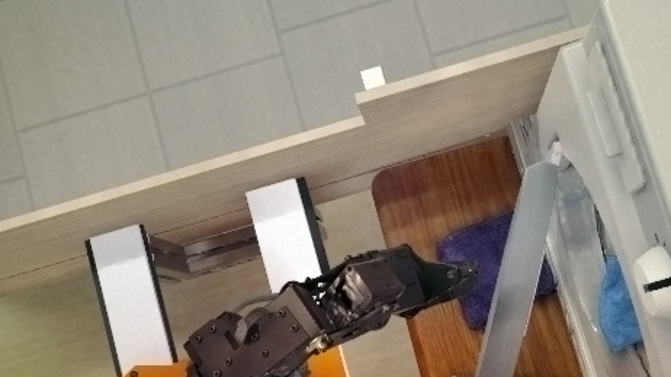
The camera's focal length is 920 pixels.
Straight-line distance, the washing machine soap drawer at column 616, row 137 to the washing machine door at column 533, row 195: 5 in.
The nearer to the camera, of point column 179, row 266 and the washing machine soap drawer at column 616, row 137, is the washing machine soap drawer at column 616, row 137.
Looking through the camera, the washing machine door at column 533, row 195 is about 29 in away.
In this photo, of point column 193, row 28 and the washing machine dial at column 652, row 286, the one closer to the camera is the washing machine dial at column 652, row 286.
The distance from the camera to point column 202, row 58 comes out to 80 in.
The distance from the camera to point column 478, row 203 is 41 in.
